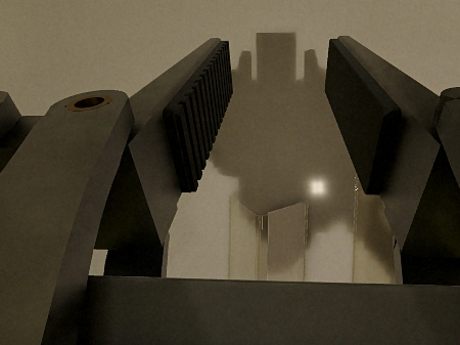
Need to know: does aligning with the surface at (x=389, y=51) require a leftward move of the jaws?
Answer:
no
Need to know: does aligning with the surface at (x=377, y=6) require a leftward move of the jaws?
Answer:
no
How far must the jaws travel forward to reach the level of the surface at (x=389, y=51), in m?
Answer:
around 0.102 metres
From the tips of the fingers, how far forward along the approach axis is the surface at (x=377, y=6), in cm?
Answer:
around 11.8 centimetres
